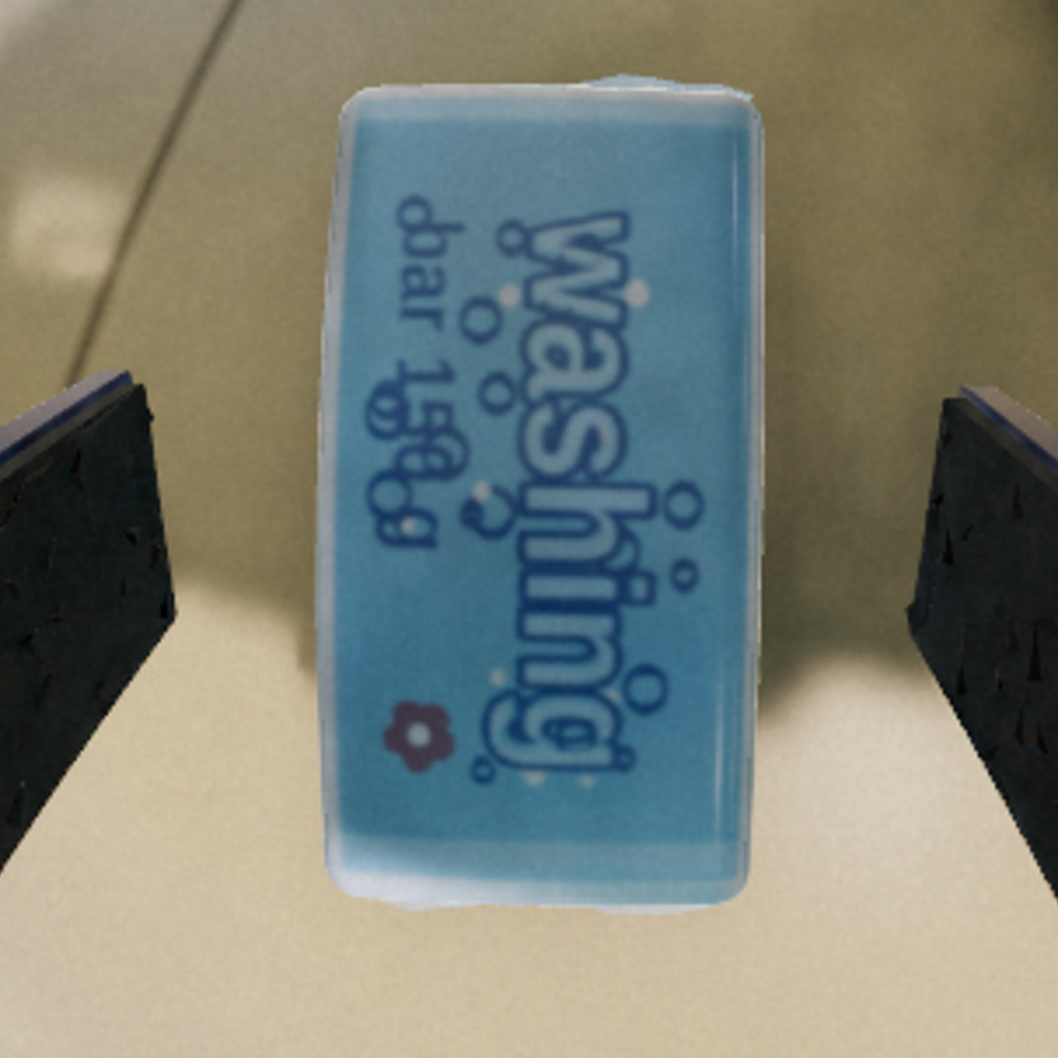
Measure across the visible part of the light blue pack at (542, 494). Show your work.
True span ≈ 4.9 cm
Endpoints: (317, 494), (761, 494)
Apparent span = 761 − 317 = 444 px
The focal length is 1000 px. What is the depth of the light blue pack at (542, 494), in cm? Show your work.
Depth = focal length × true span / apparent span = 1000 × 4.9 / 444 = 11.0 cm
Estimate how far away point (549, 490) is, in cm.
10.7
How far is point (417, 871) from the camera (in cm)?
10.5
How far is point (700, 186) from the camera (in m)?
0.109
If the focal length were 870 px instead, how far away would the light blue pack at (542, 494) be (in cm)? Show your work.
Depth = focal length × true span / apparent span = 870 × 4.9 / 444 = 9.6 cm
